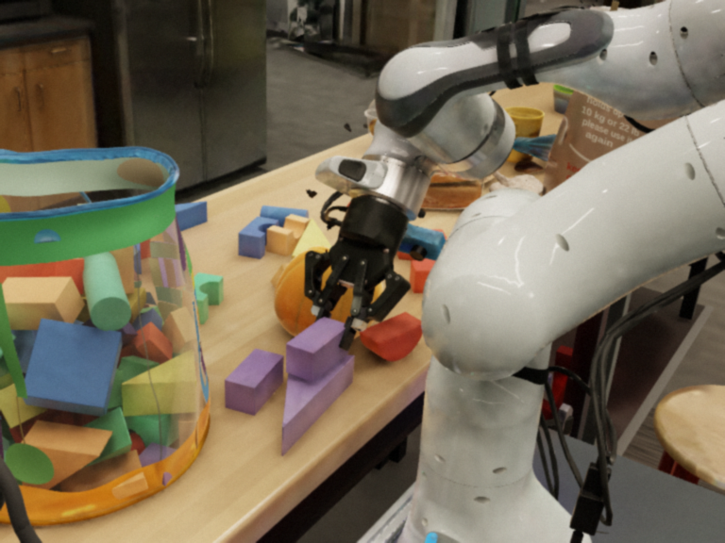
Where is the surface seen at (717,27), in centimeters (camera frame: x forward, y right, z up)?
(75.4, 31.2, 21.4)

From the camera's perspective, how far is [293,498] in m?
0.872

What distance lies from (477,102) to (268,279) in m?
0.474

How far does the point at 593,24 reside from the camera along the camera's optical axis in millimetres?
800

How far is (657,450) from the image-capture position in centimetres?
262.6

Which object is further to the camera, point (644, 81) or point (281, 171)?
point (281, 171)

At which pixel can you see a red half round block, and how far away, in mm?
(402, 339), 1068 mm

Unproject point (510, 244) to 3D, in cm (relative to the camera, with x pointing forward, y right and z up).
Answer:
(67.1, 11.6, 2.1)

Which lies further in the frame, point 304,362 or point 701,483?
point 701,483

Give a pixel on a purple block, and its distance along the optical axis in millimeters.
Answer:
[252,389], 940 millimeters

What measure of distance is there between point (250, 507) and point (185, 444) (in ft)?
0.303

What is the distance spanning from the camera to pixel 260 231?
132.1 cm

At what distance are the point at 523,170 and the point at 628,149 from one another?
42.42 inches

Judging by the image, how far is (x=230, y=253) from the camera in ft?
4.374

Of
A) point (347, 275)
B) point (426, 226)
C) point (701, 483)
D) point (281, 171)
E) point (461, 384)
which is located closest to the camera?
point (461, 384)

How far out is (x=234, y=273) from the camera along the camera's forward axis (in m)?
1.269

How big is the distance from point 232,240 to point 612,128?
69.5cm

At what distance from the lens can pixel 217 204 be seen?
151.2 cm

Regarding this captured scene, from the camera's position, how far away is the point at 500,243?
26.57 inches
